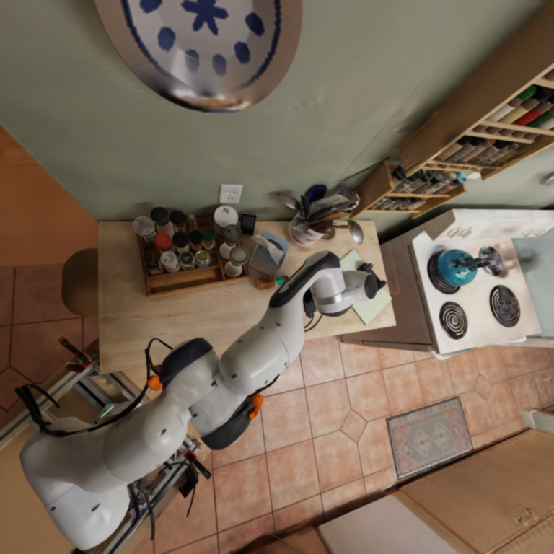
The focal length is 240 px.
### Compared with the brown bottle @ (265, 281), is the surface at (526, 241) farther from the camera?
Yep.

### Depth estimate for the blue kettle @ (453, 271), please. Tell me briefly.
The blue kettle @ (453, 271) sits about 118.7 cm away.

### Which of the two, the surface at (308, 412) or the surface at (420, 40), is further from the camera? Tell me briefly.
Probably the surface at (308, 412).

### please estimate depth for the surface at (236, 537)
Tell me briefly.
Roughly 155.7 cm from the viewpoint.

